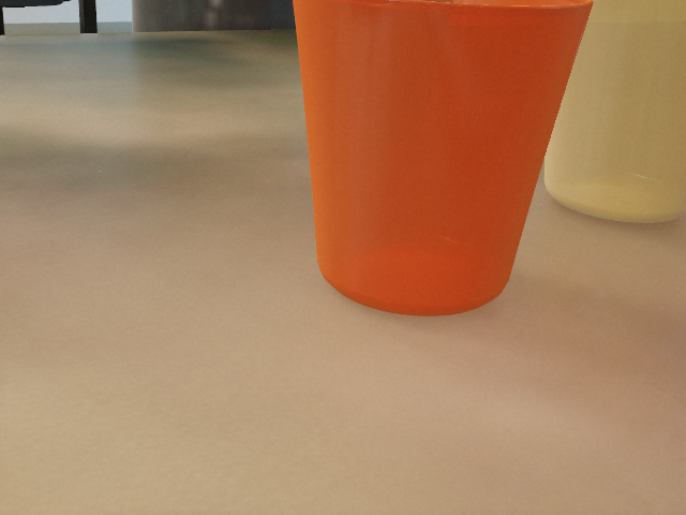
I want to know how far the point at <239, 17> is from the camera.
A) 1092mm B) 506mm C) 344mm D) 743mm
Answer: D)
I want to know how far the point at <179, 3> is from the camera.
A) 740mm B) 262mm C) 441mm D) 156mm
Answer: A)
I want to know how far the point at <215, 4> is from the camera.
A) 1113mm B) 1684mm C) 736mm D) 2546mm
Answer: C)
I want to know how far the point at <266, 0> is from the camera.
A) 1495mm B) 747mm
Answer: B)
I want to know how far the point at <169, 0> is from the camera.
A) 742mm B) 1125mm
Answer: A)
